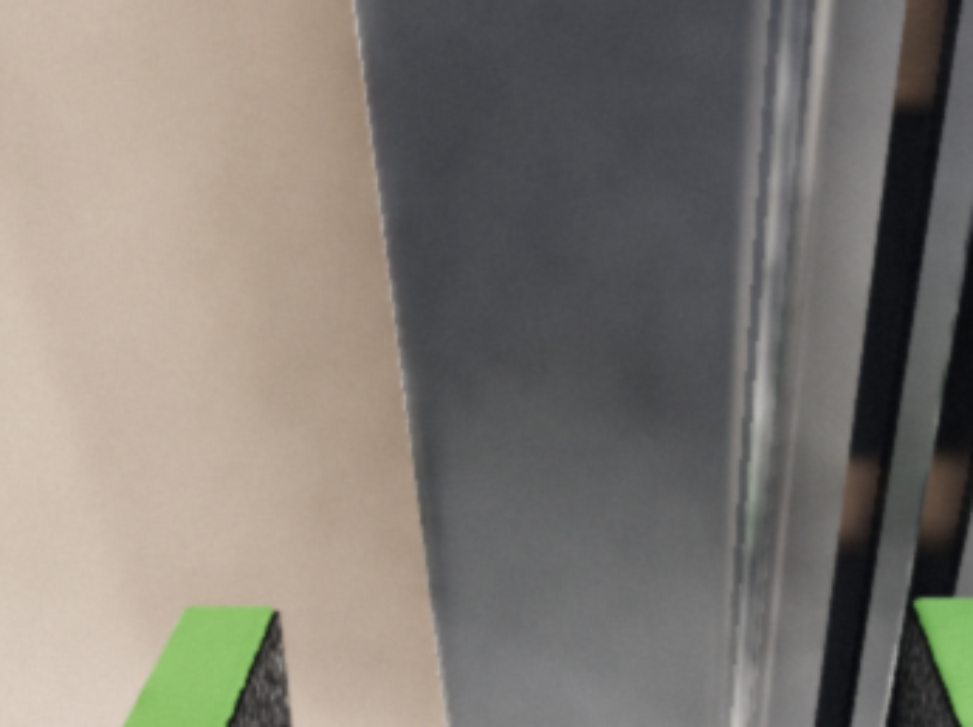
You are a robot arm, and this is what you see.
Please state the horizontal and vertical adjustment that aligns the gripper's axis with the surface at [193, 111].
a: 2 in to the left, 2 in up
b: 2 in to the right, 2 in down
c: 2 in to the right, 2 in up
d: 2 in to the left, 2 in down
Answer: a: 2 in to the left, 2 in up
In this picture, the surface at [325, 159] is left of the gripper or right?
a: left
b: right
Answer: a: left
For the tool to point directly at the surface at [325, 159], does it move up or down in the camera picture?
a: down
b: up
Answer: b: up
How far is the surface at [325, 159] from me, looking through this camera?
a: 4 in
b: 8 in
c: 5 in
Answer: c: 5 in
